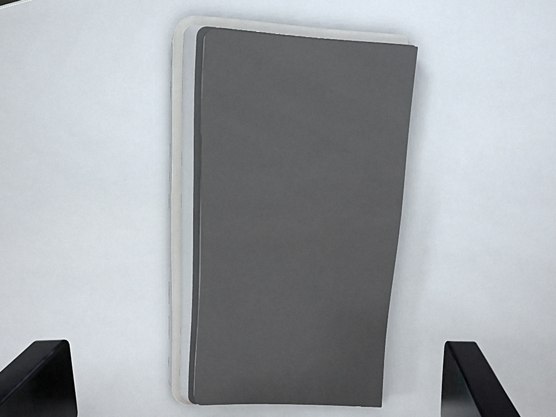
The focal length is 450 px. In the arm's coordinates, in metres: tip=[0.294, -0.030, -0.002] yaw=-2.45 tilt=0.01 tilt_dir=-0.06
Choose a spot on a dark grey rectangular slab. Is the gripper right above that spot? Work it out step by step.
Dark grey rectangular slab: at (256, 140)
Spot straight below the gripper: (287, 242)
Offset right in the picture: about -0.012 m
Offset up in the picture: about 0.042 m
Picture right, in the arm's axes = (cos(yaw), sin(yaw)) = (cos(-2.45), sin(-2.45)) = (-0.770, -0.638)
Picture up, in the arm's axes = (-sin(yaw), cos(yaw)) = (0.638, -0.770)
Move = offset right * picture right + offset up * picture up = -0.012 * (-0.770, -0.638) + 0.042 * (0.638, -0.770) = (0.036, -0.025) m
Target = tip + move = (0.294, -0.030) + (0.036, -0.025) = (0.330, -0.055) m
Length of the move = sqrt(0.036^2 + (-0.025)^2) = 0.044 m
Lined up (within 0.02 m)? 0.044 >= 0.02, so no
